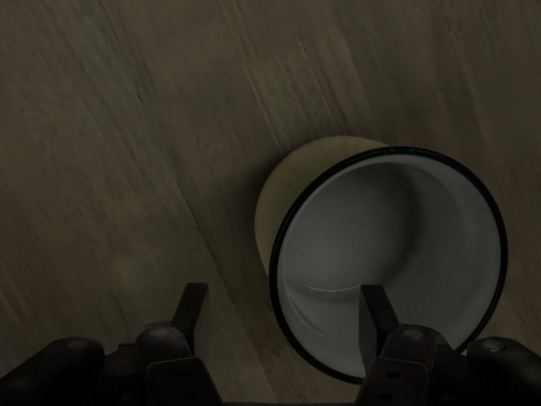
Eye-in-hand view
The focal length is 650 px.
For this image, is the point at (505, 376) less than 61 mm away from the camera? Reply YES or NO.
NO

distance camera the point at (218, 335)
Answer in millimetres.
334 mm

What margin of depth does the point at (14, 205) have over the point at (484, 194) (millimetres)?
57 mm

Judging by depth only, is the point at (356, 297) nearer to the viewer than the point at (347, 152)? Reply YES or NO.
NO

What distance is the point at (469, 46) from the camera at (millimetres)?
322 mm

